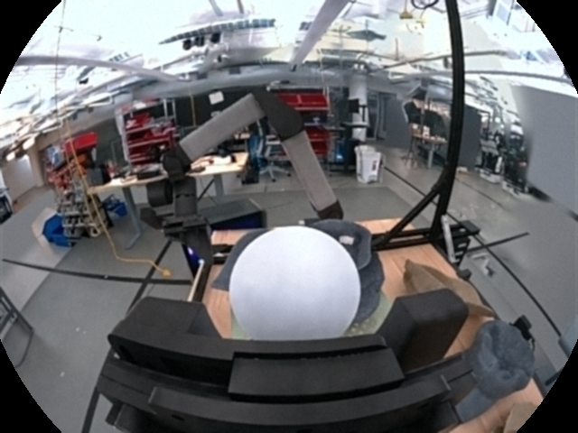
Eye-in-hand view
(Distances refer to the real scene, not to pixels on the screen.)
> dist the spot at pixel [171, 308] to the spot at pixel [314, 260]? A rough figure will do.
roughly 5cm
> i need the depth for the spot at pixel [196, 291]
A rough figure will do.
Somewhere near 47cm.
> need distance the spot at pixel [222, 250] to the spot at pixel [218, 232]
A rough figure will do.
Around 15cm.
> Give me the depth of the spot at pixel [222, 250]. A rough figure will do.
Estimated at 62cm.
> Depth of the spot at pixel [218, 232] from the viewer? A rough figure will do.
75cm from the camera.
